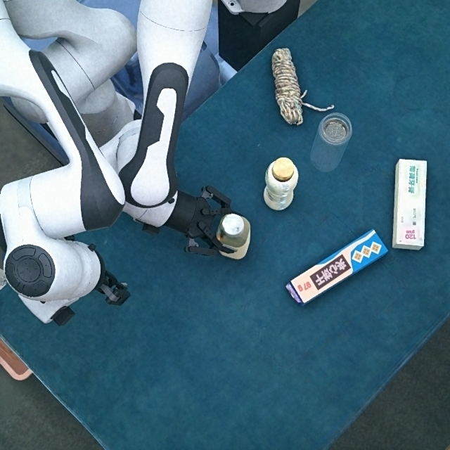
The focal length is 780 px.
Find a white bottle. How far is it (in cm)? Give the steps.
Pixel: (278, 193)
Edges: (266, 183), (293, 189)
Size in pixels = √((293 − 266)² + (189 − 183)²) = 28 px
Real size ≈ 5.4 cm
Distance from the camera = focal length × real size / size in pixels = 780 × 5.4 / 28 = 150.4 cm
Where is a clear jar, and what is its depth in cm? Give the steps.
Pixel: (323, 151)
Edges: (315, 135), (345, 148)
Size in pixels = √((345 − 315)² + (148 − 135)²) = 33 px
Real size ≈ 6.7 cm
Distance from the camera = focal length × real size / size in pixels = 780 × 6.7 / 33 = 158.4 cm
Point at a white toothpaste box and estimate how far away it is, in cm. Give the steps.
Pixel: (414, 195)
Edges: (407, 248), (411, 160)
Size in pixels = √((411 − 407)² + (248 − 160)²) = 88 px
Real size ≈ 19.1 cm
Distance from the camera = focal length × real size / size in pixels = 780 × 19.1 / 88 = 169.3 cm
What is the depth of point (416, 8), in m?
1.81
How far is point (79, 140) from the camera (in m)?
1.06
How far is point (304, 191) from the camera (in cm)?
170.4
